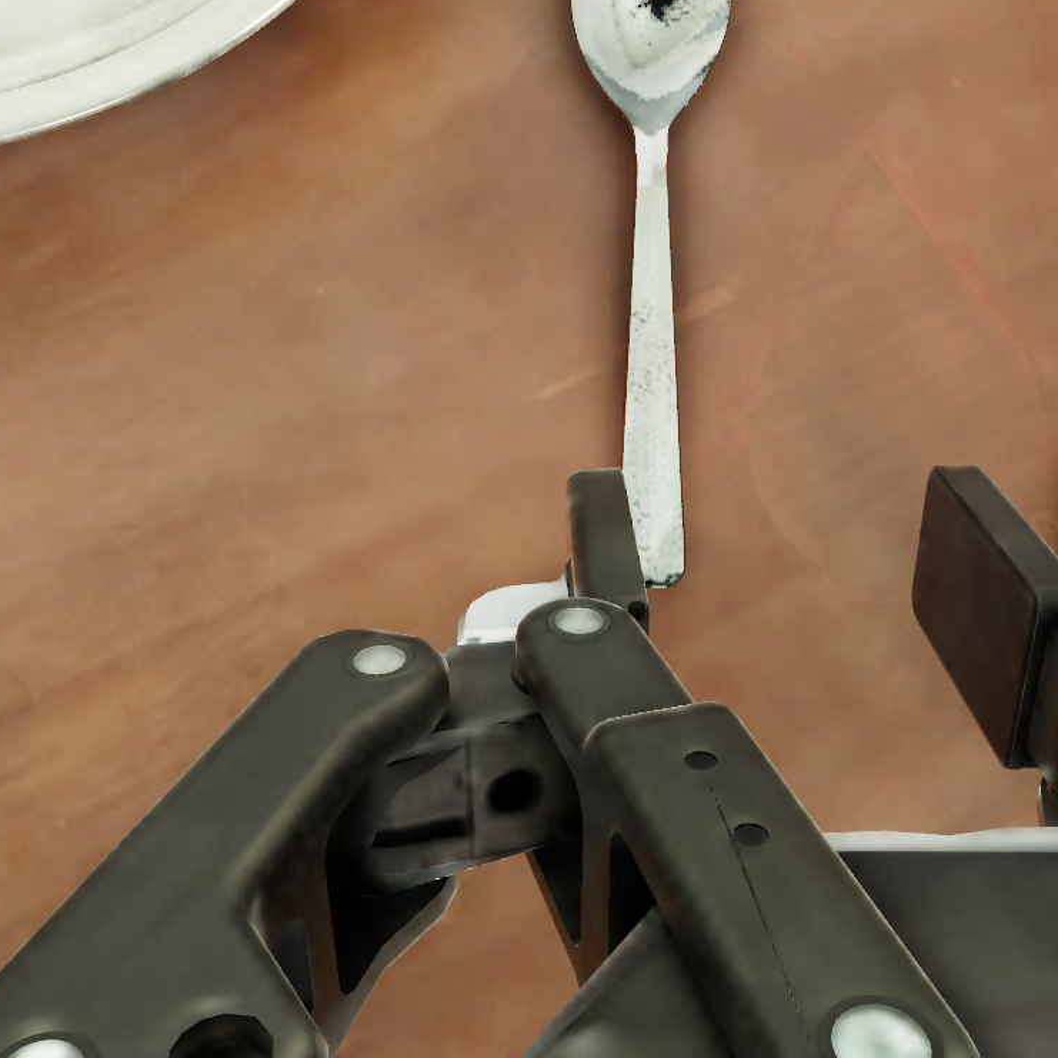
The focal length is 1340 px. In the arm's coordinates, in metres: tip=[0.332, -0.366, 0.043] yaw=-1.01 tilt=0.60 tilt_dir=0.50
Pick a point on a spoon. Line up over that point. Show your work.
Spoon: at (646, 60)
Where the gripper would land: (692, 576)
Offset right in the image ≈ -0.005 m
Offset up in the image ≈ 0.097 m
Image right, in the arm's axes = (cos(yaw), sin(yaw)) = (cos(-1.01), sin(-1.01)) = (0.532, -0.847)
Image up, in the arm's axes = (-sin(yaw), cos(yaw)) = (0.847, 0.532)
Move = offset right * image right + offset up * image up = -0.005 * (0.532, -0.847) + 0.097 * (0.847, 0.532) = (0.079, 0.056) m
New position = tip + move = (0.332, -0.366) + (0.079, 0.056) = (0.411, -0.310) m
Distance to move = sqrt(0.079^2 + 0.056^2) = 0.097 m
Lined up before moving (within 0.02 m)? 0.097 >= 0.02, so no
